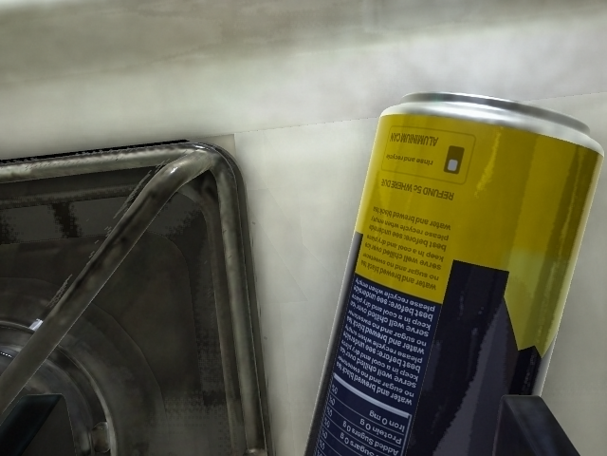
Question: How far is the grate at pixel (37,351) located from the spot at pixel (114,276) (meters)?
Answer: That's roughly 0.059 m.

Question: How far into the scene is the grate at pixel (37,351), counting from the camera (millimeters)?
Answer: The camera is 157 mm from the grate at pixel (37,351).

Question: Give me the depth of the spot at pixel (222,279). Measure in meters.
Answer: Approximately 0.186 m.

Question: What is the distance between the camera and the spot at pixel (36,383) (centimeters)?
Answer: Close to 19.5 cm.

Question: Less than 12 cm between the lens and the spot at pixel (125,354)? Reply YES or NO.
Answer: NO

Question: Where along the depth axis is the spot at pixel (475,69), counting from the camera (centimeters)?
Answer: Somewhere near 17.6 cm.

